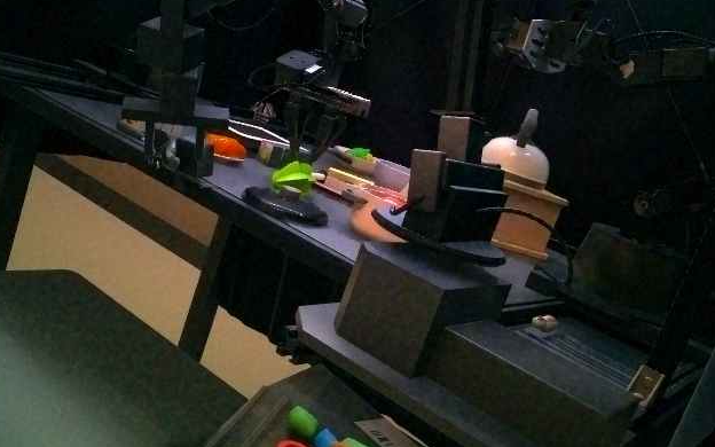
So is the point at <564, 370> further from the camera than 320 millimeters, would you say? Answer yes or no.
yes
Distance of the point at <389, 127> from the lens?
1694 millimeters
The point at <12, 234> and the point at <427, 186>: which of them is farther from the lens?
the point at <12, 234>
